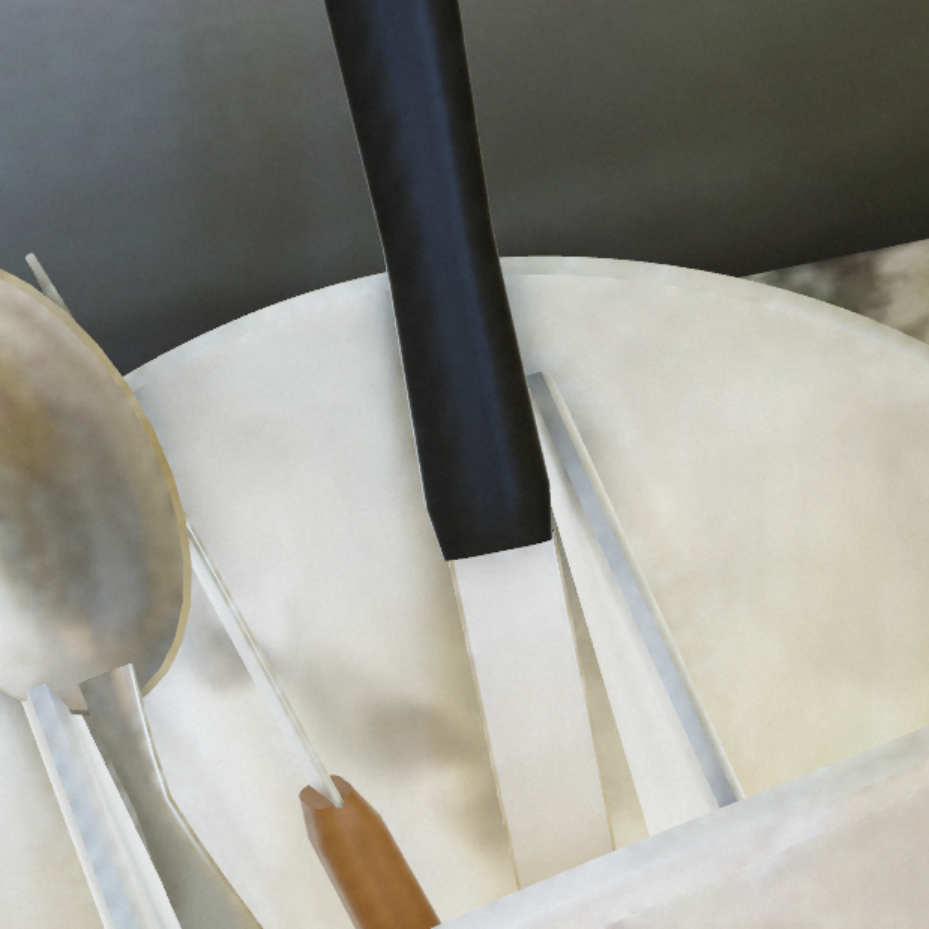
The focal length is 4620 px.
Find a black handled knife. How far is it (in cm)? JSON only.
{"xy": [438, 339], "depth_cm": 58.0}
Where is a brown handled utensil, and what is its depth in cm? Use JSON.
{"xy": [387, 892], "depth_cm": 58.8}
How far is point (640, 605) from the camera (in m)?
0.569
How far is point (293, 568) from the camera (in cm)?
60.9
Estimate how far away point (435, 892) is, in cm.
64.6
